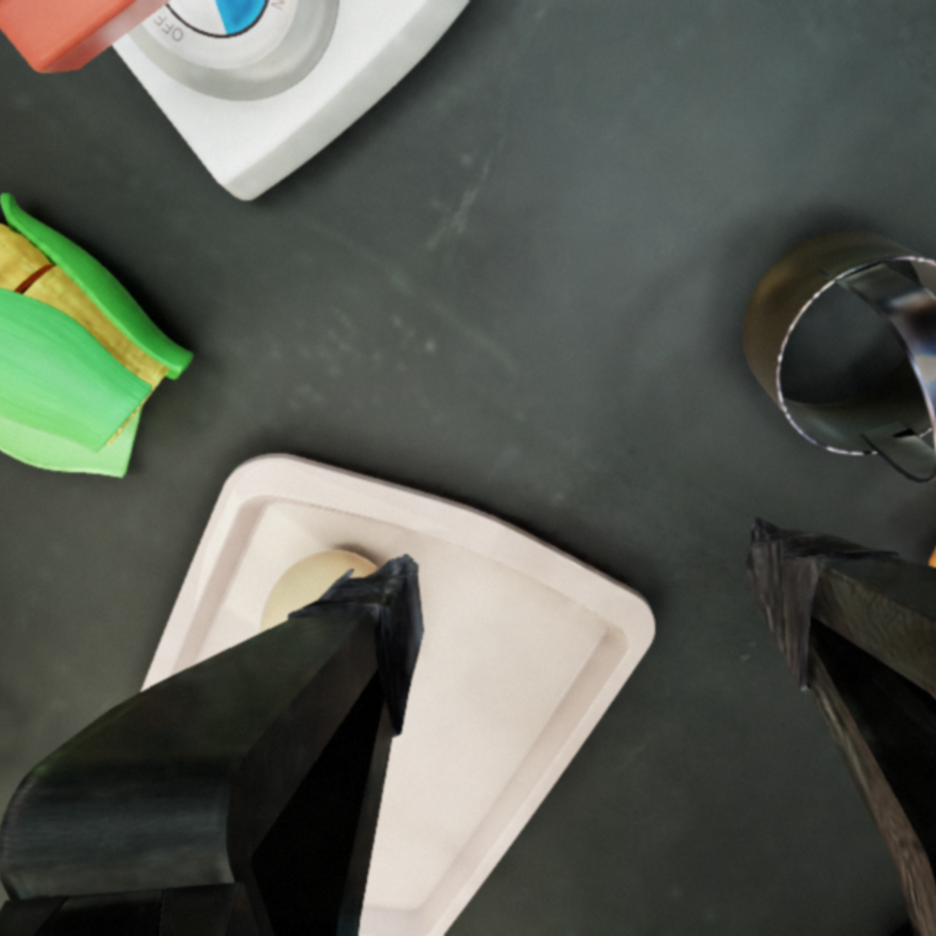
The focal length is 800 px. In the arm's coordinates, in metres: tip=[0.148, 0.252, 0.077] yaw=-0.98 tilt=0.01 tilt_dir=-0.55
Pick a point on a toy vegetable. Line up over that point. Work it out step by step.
Toy vegetable: at (50, 361)
Going straight down, the gripper lands at: (544, 358)
Error right in the picture ~ -0.117 m
Error up in the picture ~ 0.023 m
Picture right, in the arm's axes = (cos(yaw), sin(yaw)) = (cos(-0.98), sin(-0.98)) = (0.557, -0.830)
Picture up, in the arm's axes = (-sin(yaw), cos(yaw)) = (0.830, 0.557)
Move = error right * picture right + error up * picture up = -0.117 * (0.557, -0.830) + 0.023 * (0.830, 0.557) = (-0.046, 0.110) m
New position = tip + move = (0.148, 0.252) + (-0.046, 0.110) = (0.102, 0.362) m
Length of the move = sqrt((-0.046)**2 + 0.110**2) = 0.119 m
Lined up before the move (within 0.02 m)? 0.119 >= 0.02, so no
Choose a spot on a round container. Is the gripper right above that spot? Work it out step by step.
Round container: at (885, 419)
Going straight down, the gripper lands at: (544, 358)
Error right in the picture ~ 0.100 m
Error up in the picture ~ -0.019 m
Picture right, in the arm's axes = (cos(yaw), sin(yaw)) = (cos(-0.98), sin(-0.98)) = (0.557, -0.830)
Picture up, in the arm's axes = (-sin(yaw), cos(yaw)) = (0.830, 0.557)
Move = error right * picture right + error up * picture up = 0.100 * (0.557, -0.830) + (-0.019) * (0.830, 0.557) = (0.040, -0.094) m
New position = tip + move = (0.148, 0.252) + (0.040, -0.094) = (0.188, 0.158) m
Length of the move = sqrt(0.040**2 + (-0.094)**2) = 0.102 m
Lined up (within 0.02 m)? 0.102 >= 0.02, so no
